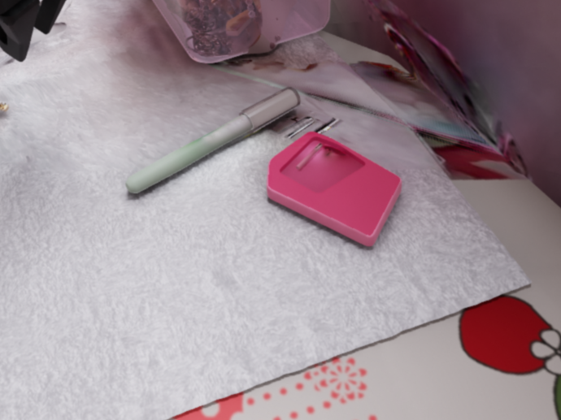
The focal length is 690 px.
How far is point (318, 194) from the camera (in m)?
0.356
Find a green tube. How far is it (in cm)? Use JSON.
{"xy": [141, 176], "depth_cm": 37.6}
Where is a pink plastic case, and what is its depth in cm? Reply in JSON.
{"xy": [346, 194], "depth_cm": 35.3}
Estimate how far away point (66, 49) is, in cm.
49.8
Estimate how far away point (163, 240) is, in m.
0.354
